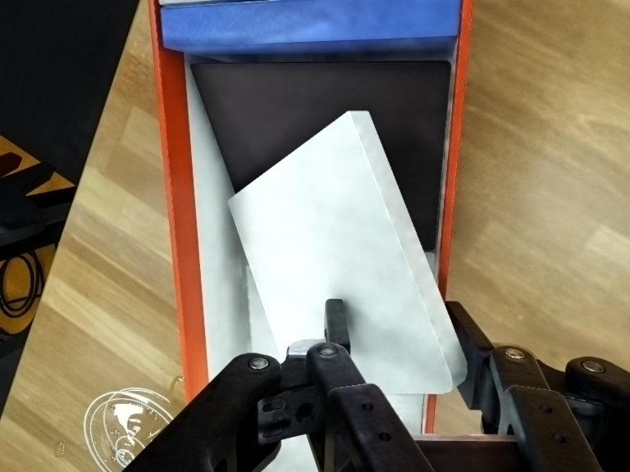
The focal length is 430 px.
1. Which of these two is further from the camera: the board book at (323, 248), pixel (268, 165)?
Pixel (268, 165).
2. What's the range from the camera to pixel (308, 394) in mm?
115 mm.
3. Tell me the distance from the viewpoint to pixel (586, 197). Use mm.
214 mm.
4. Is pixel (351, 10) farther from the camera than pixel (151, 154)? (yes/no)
No.
